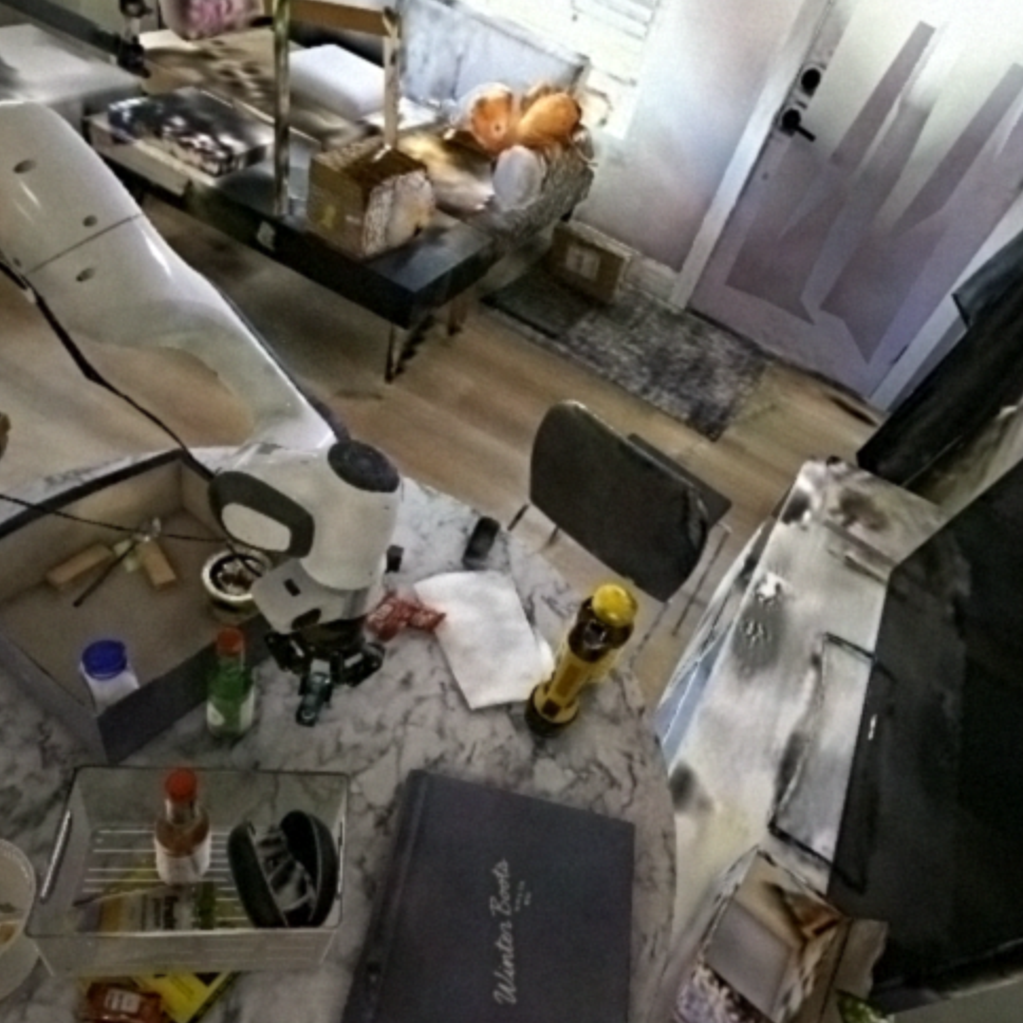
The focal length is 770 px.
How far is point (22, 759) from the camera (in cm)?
83.4
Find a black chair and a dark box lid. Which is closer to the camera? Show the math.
Black chair: pixel (645, 516), depth: about 151.4 cm
Dark box lid: pixel (525, 966), depth: about 80.9 cm
Comparison: 80.9 < 151.4
Closer: dark box lid
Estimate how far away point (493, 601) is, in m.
1.155
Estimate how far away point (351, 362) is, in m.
2.660
